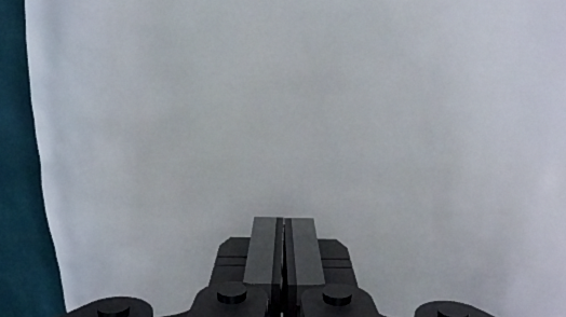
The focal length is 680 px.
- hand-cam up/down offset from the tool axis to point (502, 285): down 1.0in
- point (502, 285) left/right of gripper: right
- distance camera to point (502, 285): 7.8in
